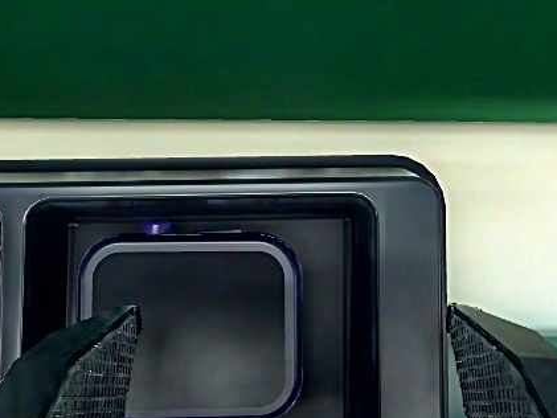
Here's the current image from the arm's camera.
farther of pixel (446, 365) and pixel (390, 413): pixel (446, 365)
farther of pixel (402, 331) and pixel (74, 150): pixel (74, 150)
pixel (183, 229) depth from viewpoint (millimeters): 133
